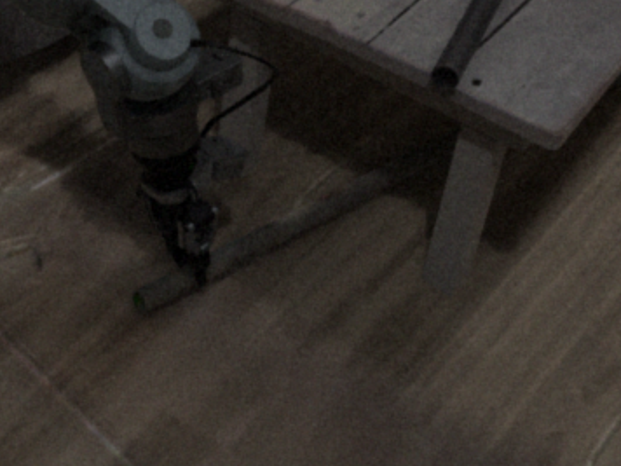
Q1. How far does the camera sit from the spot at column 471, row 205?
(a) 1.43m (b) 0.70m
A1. a

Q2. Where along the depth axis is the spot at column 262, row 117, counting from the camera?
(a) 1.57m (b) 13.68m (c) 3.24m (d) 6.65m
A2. a

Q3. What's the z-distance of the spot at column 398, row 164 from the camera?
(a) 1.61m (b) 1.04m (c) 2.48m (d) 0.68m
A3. a

